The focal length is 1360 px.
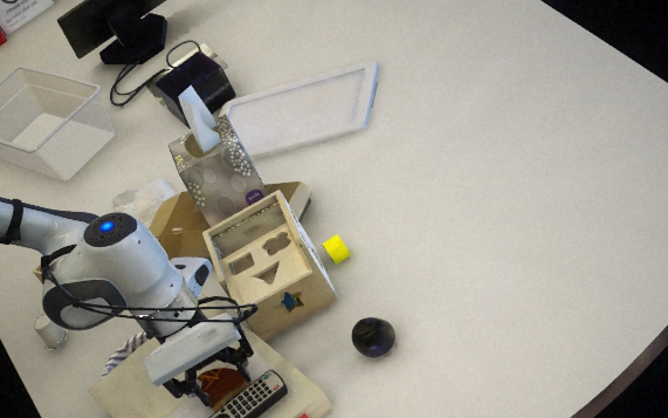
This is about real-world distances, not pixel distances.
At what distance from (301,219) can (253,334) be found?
29.0cm

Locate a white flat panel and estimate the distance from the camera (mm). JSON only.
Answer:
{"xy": [260, 116], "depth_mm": 2584}

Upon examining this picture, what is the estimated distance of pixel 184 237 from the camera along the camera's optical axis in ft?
7.613

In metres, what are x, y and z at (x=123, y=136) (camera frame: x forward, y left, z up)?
(2.769, 0.429, 0.148)

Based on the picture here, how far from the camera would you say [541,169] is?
83.53 inches

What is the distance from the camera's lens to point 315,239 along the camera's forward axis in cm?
224.1

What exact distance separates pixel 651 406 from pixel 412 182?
0.777 metres

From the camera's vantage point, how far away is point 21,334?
241.0cm

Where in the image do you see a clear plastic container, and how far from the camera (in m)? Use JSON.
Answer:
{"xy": [33, 104], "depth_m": 2.984}

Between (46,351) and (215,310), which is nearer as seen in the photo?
(215,310)

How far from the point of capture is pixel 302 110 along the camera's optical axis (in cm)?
253.5

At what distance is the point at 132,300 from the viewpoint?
1812 mm

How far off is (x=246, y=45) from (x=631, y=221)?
1.123m

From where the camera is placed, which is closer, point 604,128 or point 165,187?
point 604,128

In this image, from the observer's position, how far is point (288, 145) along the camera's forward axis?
8.069ft

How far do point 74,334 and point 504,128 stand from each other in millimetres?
814

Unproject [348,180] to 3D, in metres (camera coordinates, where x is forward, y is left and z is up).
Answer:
(2.320, -0.024, 0.048)

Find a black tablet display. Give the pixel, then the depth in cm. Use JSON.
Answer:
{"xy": [142, 42], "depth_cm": 299.5}

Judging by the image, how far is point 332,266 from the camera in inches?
85.42

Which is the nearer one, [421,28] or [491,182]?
[491,182]
